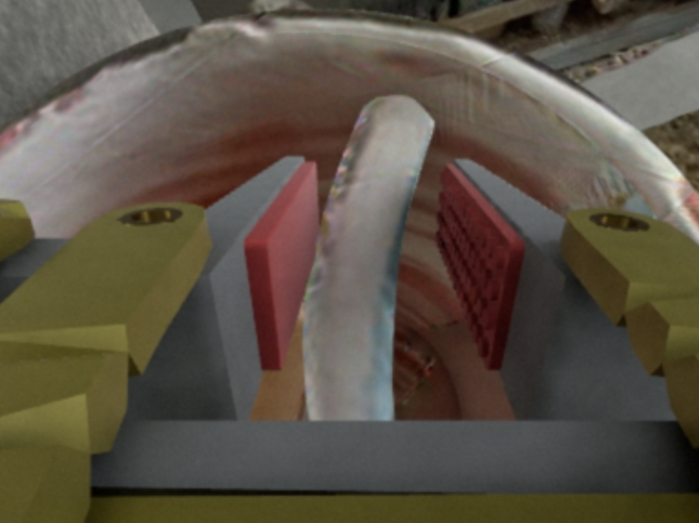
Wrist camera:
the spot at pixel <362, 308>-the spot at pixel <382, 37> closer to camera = the spot at pixel <362, 308>
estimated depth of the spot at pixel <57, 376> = 0.022 m
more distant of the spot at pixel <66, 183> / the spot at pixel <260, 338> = the spot at pixel <66, 183>
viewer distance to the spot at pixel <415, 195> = 0.176 m
